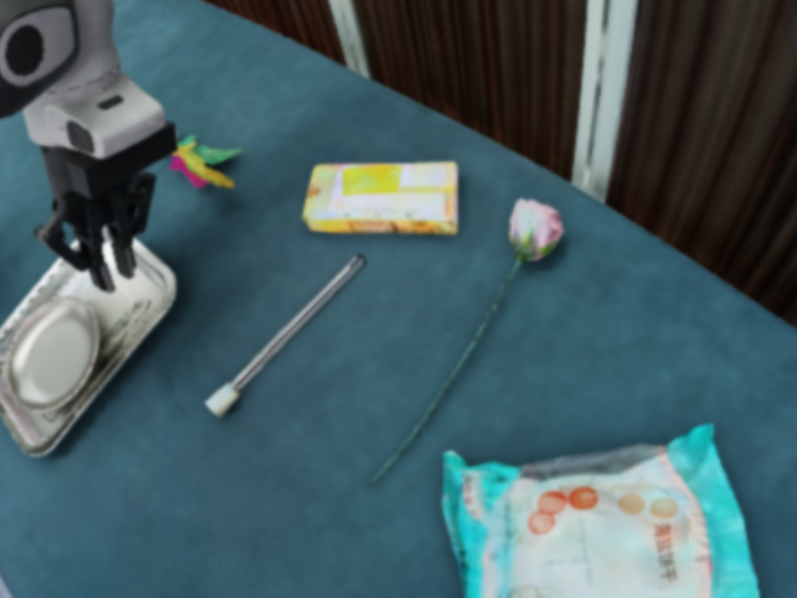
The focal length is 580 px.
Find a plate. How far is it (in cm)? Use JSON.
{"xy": [65, 345], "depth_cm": 56.0}
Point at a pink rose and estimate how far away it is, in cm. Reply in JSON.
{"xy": [526, 228], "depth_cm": 48.8}
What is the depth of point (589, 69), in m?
0.53
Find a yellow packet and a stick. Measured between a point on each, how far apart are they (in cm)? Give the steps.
Yellow packet: at (343, 189), depth ≈ 57.1 cm
Stick: at (279, 338), depth ≈ 50.5 cm
Difference in the image plane ≈ 14.8 cm
Depth difference = 57.1 - 50.5 = 6.6 cm
Distance = √(difference in the image plane² + depth difference²) = √(14.8² + 6.6²) = 16.2 cm
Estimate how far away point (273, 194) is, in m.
0.61
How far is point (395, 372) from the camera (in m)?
0.49
